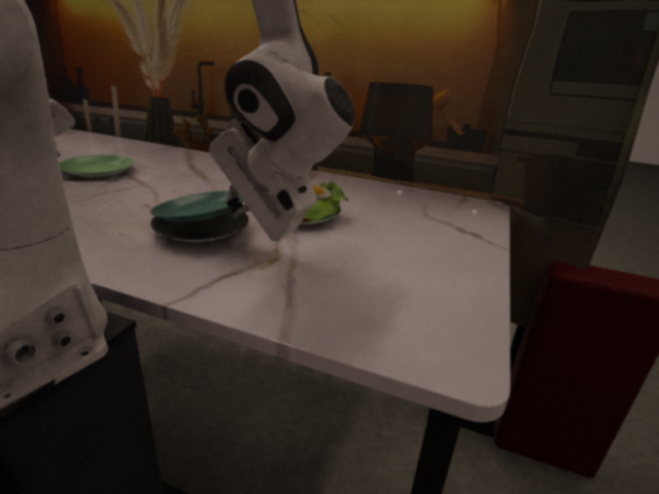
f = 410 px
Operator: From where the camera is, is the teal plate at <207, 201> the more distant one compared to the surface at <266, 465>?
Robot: No
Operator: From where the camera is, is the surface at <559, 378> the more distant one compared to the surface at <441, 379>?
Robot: Yes
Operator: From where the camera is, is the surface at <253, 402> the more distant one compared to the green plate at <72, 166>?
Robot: Yes
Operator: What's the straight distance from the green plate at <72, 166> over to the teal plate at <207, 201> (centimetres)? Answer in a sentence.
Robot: They're about 50.9cm apart.
